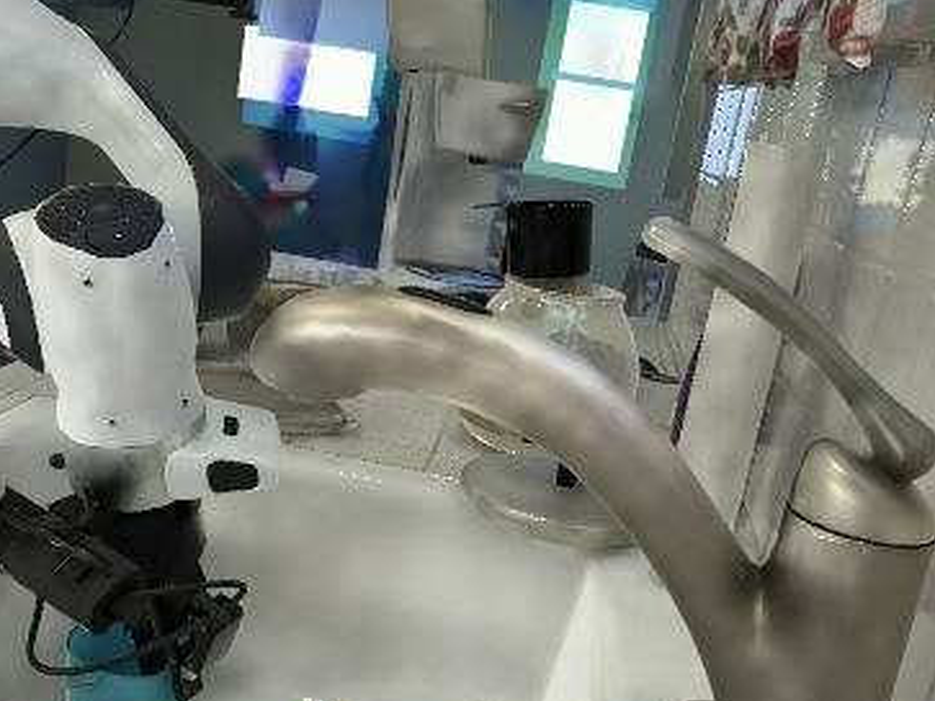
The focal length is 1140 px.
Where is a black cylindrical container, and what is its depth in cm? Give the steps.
Pixel: (555, 238)
Edges: (534, 201), (534, 278)
Size in the image = 278 - 201 = 77 px
Real size ≈ 6.3 cm
Depth = focal length * real size / size in the image = 1140 * 6.3 / 77 = 93.3 cm
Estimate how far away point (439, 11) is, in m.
1.604
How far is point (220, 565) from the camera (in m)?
0.879
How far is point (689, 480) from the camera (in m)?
0.426
